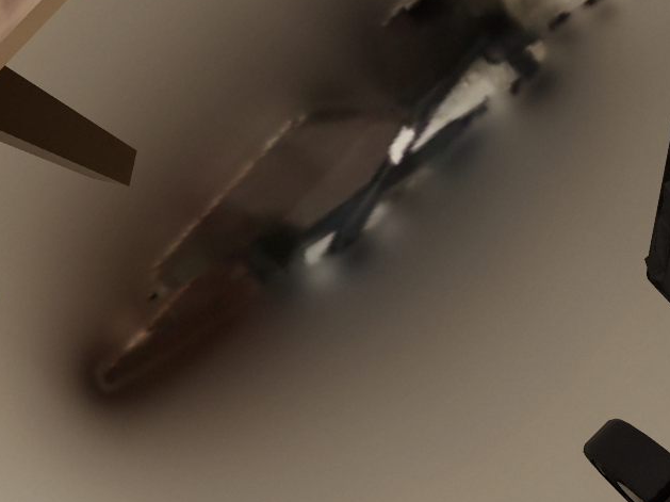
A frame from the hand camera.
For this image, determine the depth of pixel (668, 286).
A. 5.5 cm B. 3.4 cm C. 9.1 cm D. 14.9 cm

C

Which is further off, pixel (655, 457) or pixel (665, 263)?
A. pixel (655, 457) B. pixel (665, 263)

A

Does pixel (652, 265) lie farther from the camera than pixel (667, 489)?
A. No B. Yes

A

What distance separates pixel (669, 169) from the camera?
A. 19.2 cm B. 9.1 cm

B

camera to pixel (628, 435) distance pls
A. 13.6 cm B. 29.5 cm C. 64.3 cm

C

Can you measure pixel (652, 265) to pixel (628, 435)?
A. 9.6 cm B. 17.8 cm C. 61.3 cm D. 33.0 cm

C

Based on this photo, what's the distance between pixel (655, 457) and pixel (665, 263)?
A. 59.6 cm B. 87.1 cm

A

